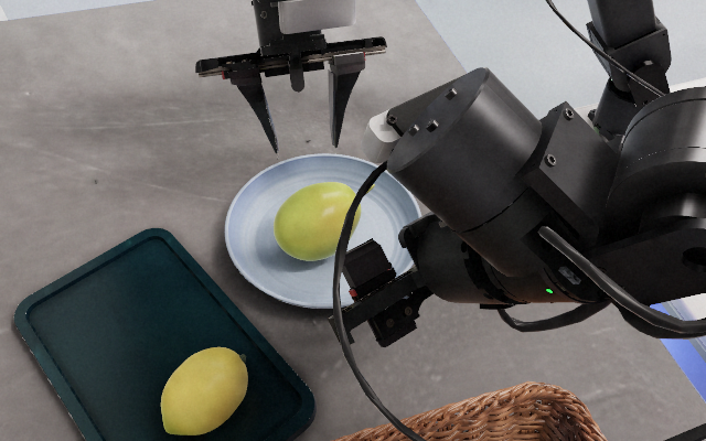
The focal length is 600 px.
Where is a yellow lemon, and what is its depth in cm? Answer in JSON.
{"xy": [201, 404], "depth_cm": 45.1}
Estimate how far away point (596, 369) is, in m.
0.536
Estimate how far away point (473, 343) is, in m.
0.550
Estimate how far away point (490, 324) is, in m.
0.563
